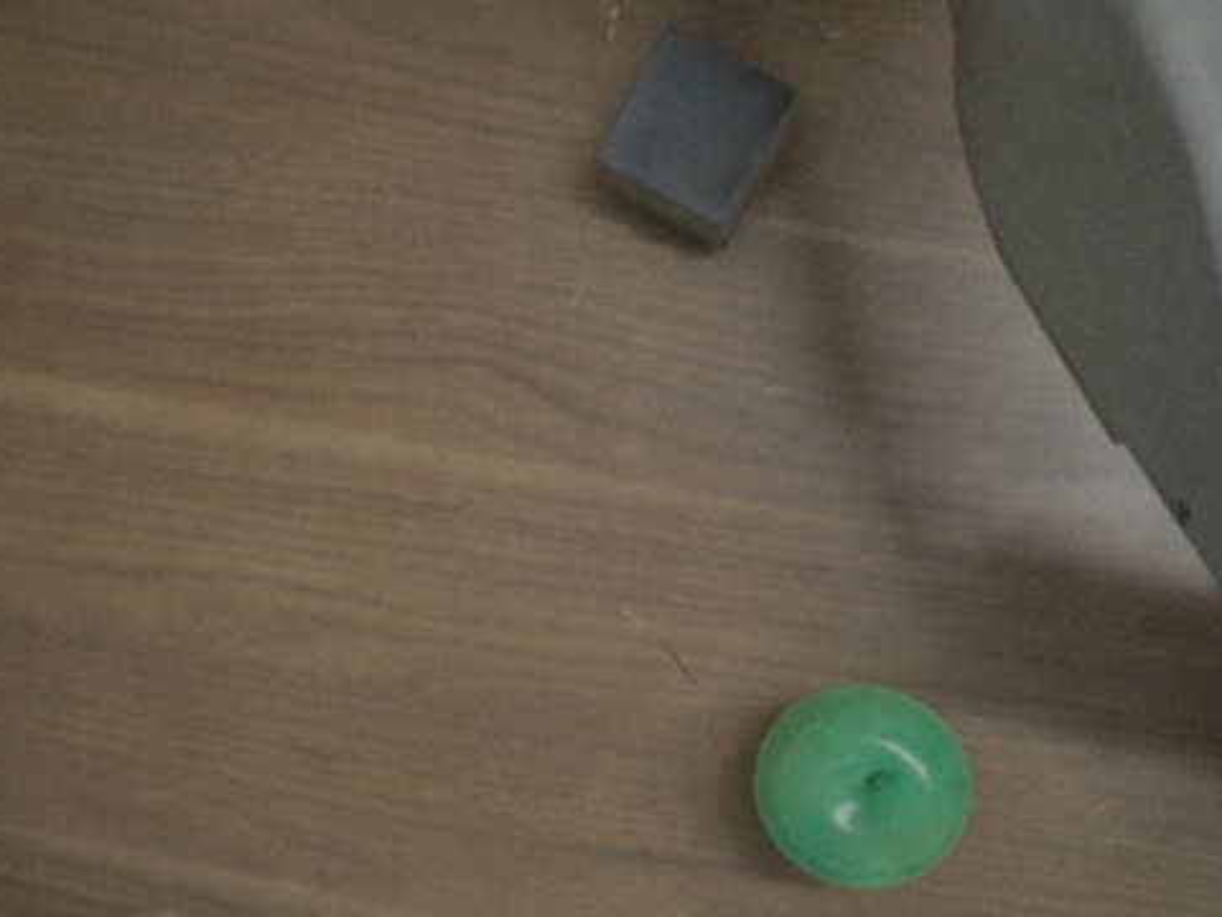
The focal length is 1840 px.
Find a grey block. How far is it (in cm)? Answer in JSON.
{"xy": [683, 126], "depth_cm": 64.9}
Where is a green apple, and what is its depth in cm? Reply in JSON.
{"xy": [866, 778], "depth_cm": 60.9}
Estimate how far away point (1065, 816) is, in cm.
67.0
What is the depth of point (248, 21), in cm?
72.2
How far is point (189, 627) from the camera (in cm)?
71.3
